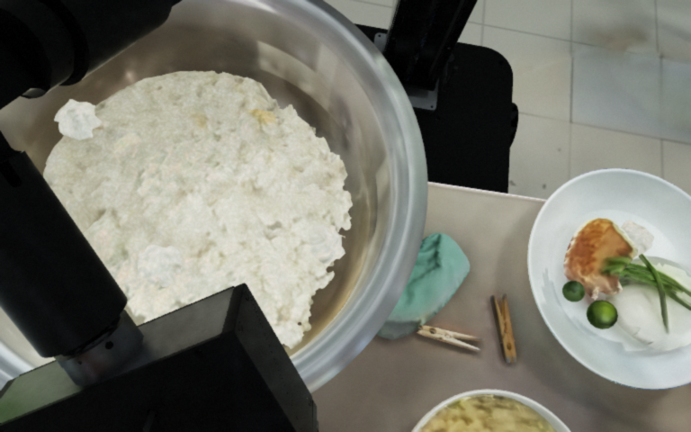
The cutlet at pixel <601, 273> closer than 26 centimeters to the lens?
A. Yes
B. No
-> B
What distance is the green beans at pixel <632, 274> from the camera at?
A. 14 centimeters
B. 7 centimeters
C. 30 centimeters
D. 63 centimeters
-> D
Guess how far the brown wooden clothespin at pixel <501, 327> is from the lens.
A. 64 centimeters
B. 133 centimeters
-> A
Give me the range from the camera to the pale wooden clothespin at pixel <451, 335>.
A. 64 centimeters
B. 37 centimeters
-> A
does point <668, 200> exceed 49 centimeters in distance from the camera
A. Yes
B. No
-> A
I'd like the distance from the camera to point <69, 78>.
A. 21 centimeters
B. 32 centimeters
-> B
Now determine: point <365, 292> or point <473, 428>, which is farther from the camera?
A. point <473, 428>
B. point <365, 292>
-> A
